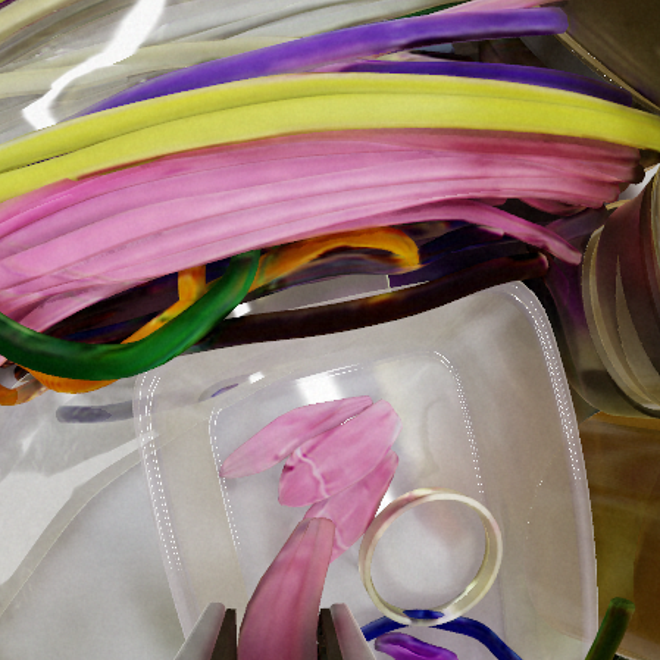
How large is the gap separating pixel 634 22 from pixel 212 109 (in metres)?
0.112

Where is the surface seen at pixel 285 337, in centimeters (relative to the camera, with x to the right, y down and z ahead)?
(-0.9, 0.2, 9.6)

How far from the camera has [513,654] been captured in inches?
5.22

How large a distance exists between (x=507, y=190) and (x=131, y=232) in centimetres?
9.4

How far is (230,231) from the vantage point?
0.098 metres

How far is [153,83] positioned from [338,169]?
46 millimetres

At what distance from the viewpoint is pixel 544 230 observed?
0.416 ft

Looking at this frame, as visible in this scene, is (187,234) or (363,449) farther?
(363,449)

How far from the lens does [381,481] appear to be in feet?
0.503

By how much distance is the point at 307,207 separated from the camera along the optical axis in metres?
0.100

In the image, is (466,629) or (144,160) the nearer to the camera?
(144,160)

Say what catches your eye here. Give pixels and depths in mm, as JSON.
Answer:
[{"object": "tape roll", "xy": [494, 557], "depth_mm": 146}, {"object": "pink petal", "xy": [278, 640], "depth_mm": 78}]

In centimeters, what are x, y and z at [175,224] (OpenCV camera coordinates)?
(-3.3, -2.3, 9.2)

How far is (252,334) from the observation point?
0.096 meters

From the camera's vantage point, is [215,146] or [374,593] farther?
[374,593]

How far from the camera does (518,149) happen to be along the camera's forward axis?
0.099 meters

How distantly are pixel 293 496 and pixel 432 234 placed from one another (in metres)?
0.106

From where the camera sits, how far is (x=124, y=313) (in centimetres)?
13.4
